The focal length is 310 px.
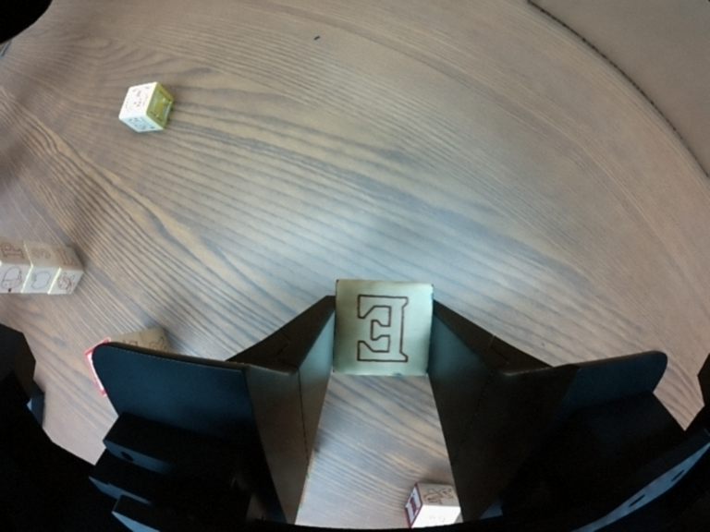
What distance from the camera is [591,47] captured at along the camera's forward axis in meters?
0.208

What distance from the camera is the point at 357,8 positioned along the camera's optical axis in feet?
0.681

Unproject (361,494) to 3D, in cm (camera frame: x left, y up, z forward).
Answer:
(-0.5, -17.4, 19.2)

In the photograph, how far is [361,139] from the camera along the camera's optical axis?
0.663ft

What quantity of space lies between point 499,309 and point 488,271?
2.8cm

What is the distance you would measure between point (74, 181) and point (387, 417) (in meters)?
0.342

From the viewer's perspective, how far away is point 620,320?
197mm

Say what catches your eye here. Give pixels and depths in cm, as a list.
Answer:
- block [400,338]: 9.2 cm

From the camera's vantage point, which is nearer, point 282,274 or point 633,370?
point 633,370

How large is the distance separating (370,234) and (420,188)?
0.151 feet

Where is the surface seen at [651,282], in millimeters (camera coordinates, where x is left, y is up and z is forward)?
(-280, -15, 198)

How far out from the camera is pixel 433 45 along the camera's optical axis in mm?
206

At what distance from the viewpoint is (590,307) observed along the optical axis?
0.197 metres

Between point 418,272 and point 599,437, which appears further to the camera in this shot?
point 418,272

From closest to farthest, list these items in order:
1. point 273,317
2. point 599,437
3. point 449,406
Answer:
point 599,437, point 449,406, point 273,317

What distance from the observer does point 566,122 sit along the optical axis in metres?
0.204

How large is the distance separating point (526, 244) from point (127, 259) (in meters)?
0.303

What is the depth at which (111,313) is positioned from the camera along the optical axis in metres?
0.197
